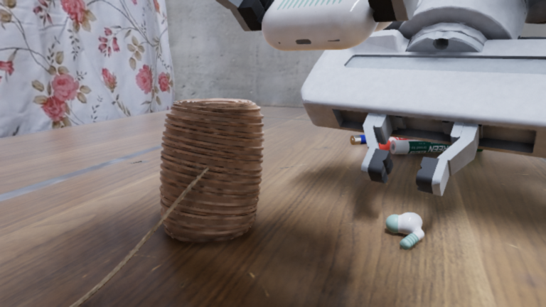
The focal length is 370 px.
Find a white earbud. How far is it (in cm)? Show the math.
Pixel: (412, 229)
Endpoints: (397, 214), (418, 241)
Span in pixels = sqrt((418 - 397)^2 + (241 - 214)^2) = 34 px
True span ≈ 2.3 cm
Depth = focal length * true span / span in pixels = 370 * 2.3 / 34 = 25.0 cm
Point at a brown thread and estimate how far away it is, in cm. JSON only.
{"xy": [195, 159], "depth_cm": 22.3}
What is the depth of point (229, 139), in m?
0.224
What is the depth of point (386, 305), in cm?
17.3
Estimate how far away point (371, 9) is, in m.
0.159
